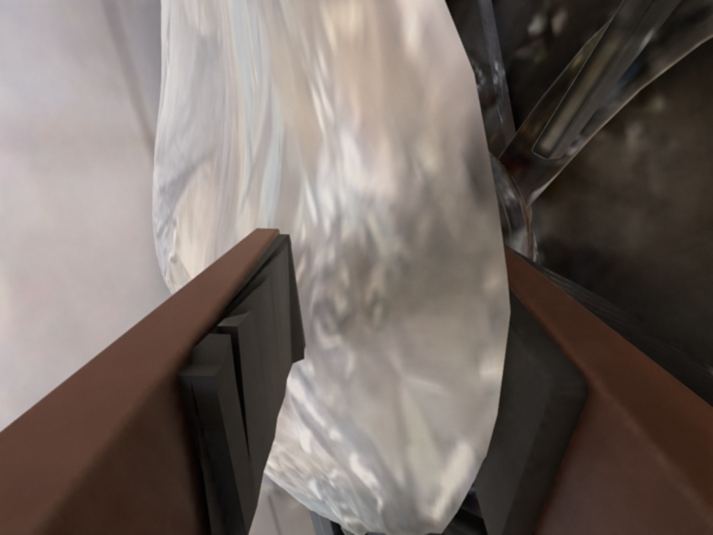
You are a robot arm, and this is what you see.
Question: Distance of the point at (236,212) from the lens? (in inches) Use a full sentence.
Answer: Relative to the camera, the point at (236,212) sits at a depth of 4.4 inches.

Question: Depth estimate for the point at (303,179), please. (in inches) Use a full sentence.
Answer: The point at (303,179) sits 2.5 inches from the camera.

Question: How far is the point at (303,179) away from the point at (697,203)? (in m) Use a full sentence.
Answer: The straight-line distance between the point at (303,179) and the point at (697,203) is 0.227 metres.

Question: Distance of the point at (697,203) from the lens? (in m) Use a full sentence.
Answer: The distance between the lens and the point at (697,203) is 0.181 metres.

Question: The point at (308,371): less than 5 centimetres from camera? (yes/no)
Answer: No.

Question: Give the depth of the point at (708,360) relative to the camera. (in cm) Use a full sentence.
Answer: The camera sees the point at (708,360) at a depth of 19.3 centimetres.

